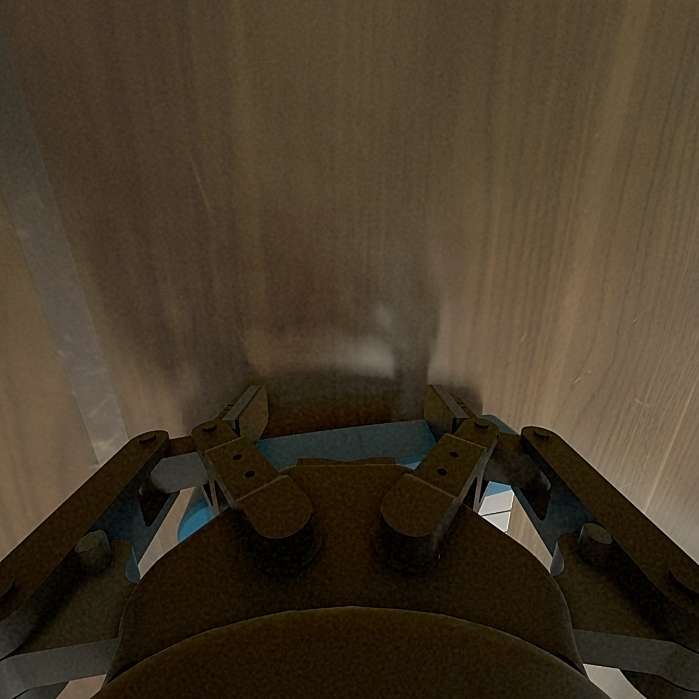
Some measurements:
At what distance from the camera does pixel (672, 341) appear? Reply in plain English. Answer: I'd estimate 6.8 inches.
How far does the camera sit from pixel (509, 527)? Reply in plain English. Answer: It's about 7.9 inches away.
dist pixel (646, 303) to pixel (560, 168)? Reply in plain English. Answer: I get 3.9 inches.
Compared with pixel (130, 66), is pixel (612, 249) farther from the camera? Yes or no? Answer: Yes.
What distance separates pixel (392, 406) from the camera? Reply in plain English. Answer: Somewhere near 6.3 inches.
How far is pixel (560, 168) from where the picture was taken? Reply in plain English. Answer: Somewhere near 5.3 inches.
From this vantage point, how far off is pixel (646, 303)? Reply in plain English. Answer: Looks like 6.4 inches.
